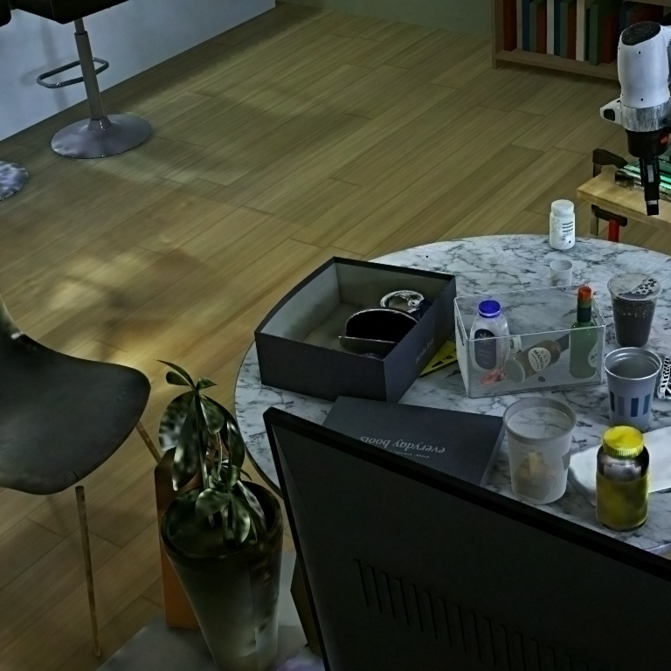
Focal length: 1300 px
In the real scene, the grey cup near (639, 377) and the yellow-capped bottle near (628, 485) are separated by 0.33 m, point to point.
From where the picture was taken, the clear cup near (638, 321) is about 2.39 m away.
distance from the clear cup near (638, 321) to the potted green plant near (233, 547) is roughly 0.92 m
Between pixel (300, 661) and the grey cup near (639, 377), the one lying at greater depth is the grey cup near (639, 377).
